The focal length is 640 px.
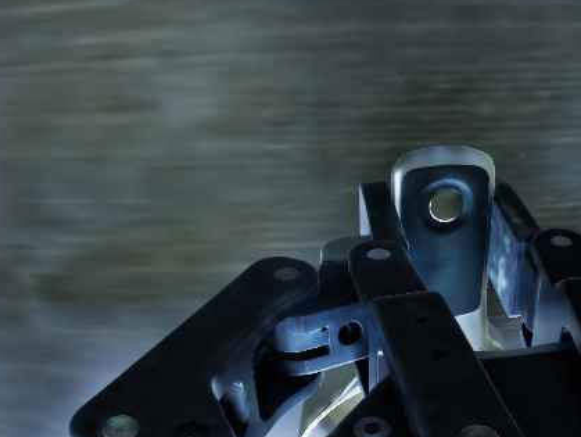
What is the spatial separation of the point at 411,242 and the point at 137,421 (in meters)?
0.089

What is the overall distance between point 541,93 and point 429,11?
0.048 m

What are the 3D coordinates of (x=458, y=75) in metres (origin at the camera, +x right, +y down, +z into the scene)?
(0.055, -0.046, 0.198)

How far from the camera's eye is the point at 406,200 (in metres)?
0.151

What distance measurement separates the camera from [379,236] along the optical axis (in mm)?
138

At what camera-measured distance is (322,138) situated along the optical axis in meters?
0.210

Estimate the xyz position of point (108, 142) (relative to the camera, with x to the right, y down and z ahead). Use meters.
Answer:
(-0.064, -0.025, 0.215)

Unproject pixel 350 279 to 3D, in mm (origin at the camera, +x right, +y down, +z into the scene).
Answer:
(12, 12, 128)

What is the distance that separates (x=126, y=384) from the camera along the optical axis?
0.303ft

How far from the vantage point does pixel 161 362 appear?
0.319 ft

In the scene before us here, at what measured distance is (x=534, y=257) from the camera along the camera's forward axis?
123mm

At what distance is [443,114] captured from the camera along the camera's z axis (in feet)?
0.670

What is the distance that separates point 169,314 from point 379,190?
118 mm

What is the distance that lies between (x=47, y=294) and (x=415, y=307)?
0.187m

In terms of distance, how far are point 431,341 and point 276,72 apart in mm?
130

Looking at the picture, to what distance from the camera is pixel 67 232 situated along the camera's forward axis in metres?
0.231

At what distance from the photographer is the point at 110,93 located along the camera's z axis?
0.680 feet
